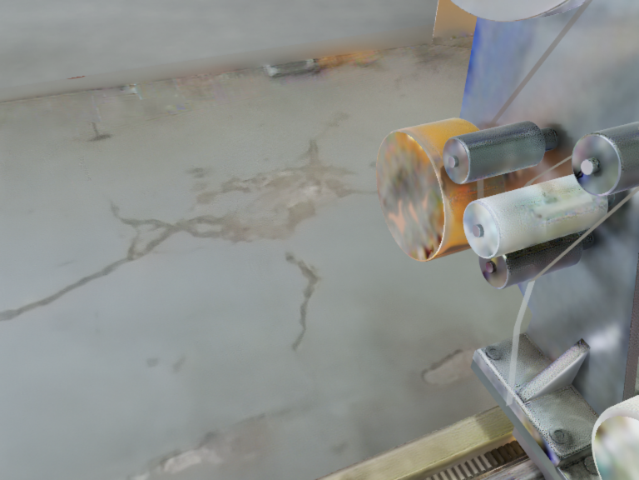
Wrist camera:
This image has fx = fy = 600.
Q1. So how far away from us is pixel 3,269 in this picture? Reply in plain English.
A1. Pixel 3,269 appears at a camera distance of 161.6 centimetres.

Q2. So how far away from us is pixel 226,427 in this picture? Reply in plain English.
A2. Pixel 226,427 appears at a camera distance of 128.8 centimetres.

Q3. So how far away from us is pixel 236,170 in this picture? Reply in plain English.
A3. Pixel 236,170 appears at a camera distance of 199.5 centimetres.

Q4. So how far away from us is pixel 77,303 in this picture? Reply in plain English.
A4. Pixel 77,303 appears at a camera distance of 153.4 centimetres.

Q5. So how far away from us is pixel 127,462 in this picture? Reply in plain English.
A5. Pixel 127,462 appears at a camera distance of 122.1 centimetres.

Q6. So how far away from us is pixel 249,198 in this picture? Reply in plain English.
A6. Pixel 249,198 appears at a camera distance of 188.4 centimetres.

